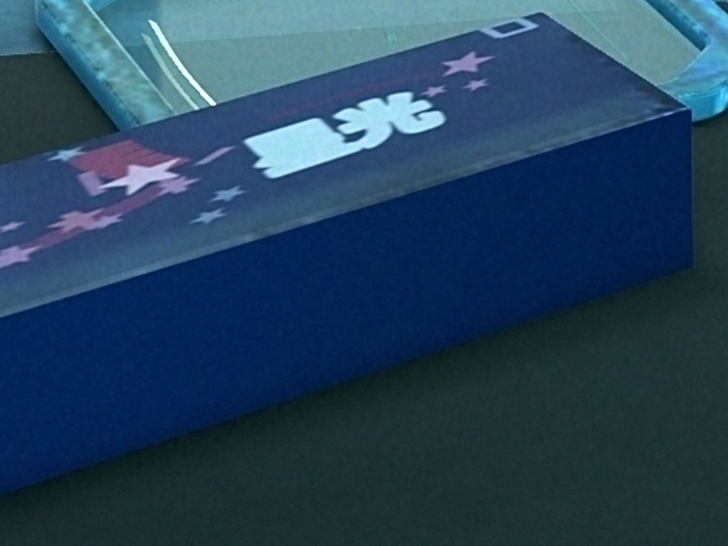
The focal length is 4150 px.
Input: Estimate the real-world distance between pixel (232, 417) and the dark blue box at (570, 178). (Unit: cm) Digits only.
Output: 8.4
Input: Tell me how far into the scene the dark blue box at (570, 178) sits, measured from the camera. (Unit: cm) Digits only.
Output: 80.0
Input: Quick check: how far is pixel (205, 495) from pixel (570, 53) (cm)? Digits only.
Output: 14.0
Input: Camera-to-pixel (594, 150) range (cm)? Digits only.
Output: 80.1
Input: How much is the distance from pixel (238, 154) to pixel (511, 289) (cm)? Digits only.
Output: 5.9
